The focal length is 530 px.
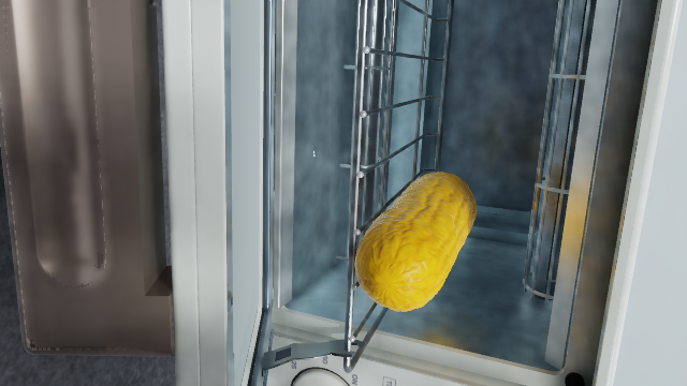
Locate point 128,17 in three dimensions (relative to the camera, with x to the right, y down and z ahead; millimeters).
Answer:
(-37, -30, 90)

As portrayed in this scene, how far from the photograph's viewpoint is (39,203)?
9.8 centimetres

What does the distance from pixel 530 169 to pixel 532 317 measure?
0.550ft

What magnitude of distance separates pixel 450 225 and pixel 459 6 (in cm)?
25.9

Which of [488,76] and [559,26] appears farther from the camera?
[488,76]

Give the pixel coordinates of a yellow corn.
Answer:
[390,275]

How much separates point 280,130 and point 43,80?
17.1 centimetres

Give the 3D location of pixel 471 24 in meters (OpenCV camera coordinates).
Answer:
(0.102, -0.135, 0.423)

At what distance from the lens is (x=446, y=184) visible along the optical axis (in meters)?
0.27

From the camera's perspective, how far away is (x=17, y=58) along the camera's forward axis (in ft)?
0.30

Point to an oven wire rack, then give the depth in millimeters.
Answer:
(352,240), 212 millimeters

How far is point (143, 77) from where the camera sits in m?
0.10

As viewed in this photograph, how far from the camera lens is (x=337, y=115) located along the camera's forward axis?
12.95 inches

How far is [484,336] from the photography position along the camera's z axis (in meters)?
0.27

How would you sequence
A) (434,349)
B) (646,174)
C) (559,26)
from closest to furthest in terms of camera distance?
1. (646,174)
2. (434,349)
3. (559,26)

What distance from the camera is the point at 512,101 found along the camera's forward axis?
42.3 centimetres

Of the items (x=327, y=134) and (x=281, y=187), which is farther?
(x=327, y=134)

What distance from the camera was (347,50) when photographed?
330 mm

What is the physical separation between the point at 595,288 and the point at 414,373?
0.291 ft
